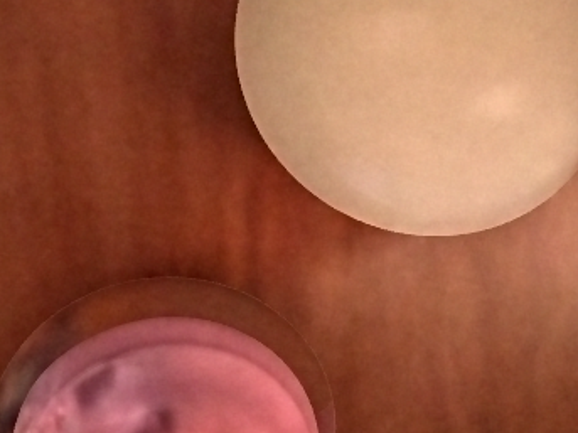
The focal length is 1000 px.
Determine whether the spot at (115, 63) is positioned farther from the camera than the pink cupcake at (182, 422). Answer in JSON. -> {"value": true}
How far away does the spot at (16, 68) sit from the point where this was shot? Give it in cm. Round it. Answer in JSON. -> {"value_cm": 16}
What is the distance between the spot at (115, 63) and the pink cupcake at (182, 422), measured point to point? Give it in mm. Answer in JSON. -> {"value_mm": 62}
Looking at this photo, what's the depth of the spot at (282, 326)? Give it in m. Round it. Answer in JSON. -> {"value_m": 0.15}
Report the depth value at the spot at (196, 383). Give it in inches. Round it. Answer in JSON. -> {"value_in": 5}
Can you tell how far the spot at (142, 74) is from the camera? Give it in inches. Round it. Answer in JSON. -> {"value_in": 6}
